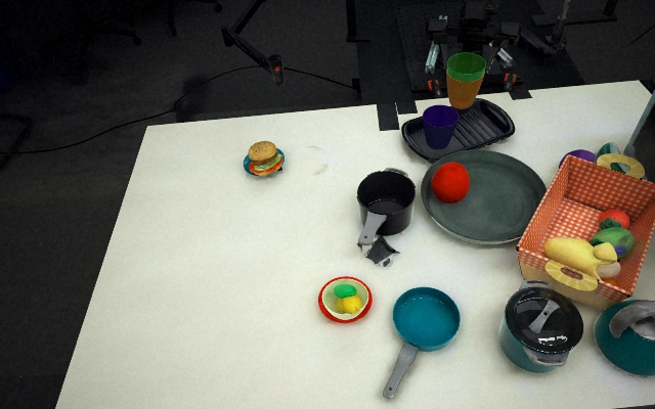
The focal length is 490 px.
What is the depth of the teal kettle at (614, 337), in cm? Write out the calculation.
Physical span ≈ 7.6 cm
Edge pixels: (594, 337), (643, 337)
Apparent span = 643 − 594 = 49 px
Distance = focal length × physical span / apparent span = 490 × 7.6 / 49 = 76.0 cm
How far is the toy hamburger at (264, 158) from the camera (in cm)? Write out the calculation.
Physical span ≈ 7.7 cm
Edge pixels: (249, 159), (282, 157)
Apparent span = √((282 − 249)² + (159 − 157)²) = 33 px
Distance = focal length × physical span / apparent span = 490 × 7.7 / 33 = 114.3 cm
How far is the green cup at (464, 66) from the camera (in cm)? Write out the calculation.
Physical span ≈ 7.6 cm
Edge pixels: (447, 66), (484, 66)
Apparent span = 484 − 447 = 37 px
Distance = focal length × physical span / apparent span = 490 × 7.6 / 37 = 100.6 cm
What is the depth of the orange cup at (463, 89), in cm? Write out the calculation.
Physical span ≈ 6.4 cm
Edge pixels: (447, 89), (478, 90)
Apparent span = √((478 − 447)² + (90 − 89)²) = 31 px
Distance = focal length × physical span / apparent span = 490 × 6.4 / 31 = 101.2 cm
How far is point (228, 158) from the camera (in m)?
1.180
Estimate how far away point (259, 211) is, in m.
1.061
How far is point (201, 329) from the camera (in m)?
0.886
